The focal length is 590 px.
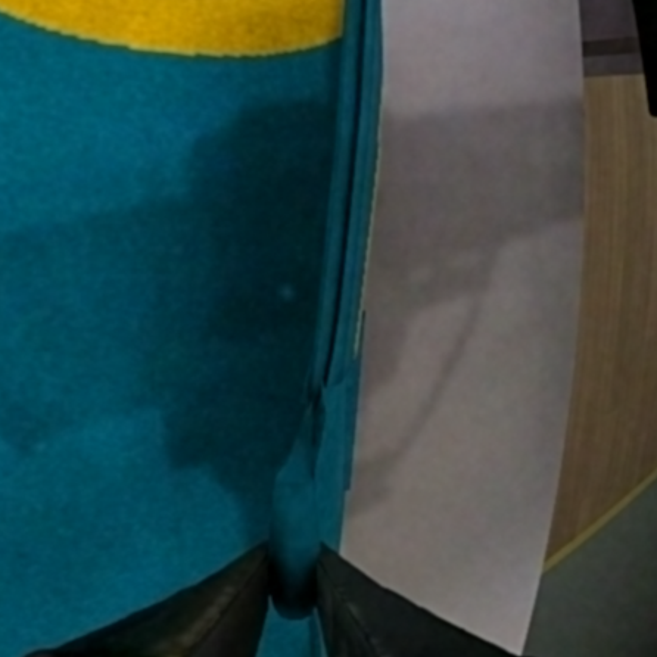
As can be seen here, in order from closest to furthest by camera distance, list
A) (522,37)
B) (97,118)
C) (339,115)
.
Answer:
(339,115), (97,118), (522,37)

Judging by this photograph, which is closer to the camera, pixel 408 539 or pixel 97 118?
pixel 97 118

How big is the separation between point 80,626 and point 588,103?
1804 mm

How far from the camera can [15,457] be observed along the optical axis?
6.70 inches

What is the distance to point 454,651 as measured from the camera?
0.274ft

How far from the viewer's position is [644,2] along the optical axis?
0.351 meters

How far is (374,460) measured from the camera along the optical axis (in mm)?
270

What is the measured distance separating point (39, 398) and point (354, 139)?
0.124 m

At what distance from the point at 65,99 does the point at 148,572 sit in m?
0.171

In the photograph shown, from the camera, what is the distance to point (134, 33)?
0.525ft

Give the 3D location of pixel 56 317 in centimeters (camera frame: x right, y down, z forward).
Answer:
(-8.3, -0.2, 16.9)

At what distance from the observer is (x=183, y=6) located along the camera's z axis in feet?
0.545

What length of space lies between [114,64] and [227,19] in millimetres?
43

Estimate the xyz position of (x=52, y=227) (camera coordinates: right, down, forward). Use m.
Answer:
(-0.083, -0.029, 0.162)

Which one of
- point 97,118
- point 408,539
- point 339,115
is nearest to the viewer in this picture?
point 339,115

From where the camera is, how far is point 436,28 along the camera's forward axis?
0.234 meters

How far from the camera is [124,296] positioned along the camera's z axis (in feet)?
0.591

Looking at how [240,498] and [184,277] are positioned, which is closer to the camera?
[184,277]

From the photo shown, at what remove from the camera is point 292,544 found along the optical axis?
137mm

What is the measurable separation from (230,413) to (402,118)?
5.40 inches

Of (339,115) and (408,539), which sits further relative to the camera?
(408,539)

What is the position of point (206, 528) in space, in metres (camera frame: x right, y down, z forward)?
(-0.046, 0.078, 0.219)

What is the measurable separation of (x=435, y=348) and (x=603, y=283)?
1.755 meters
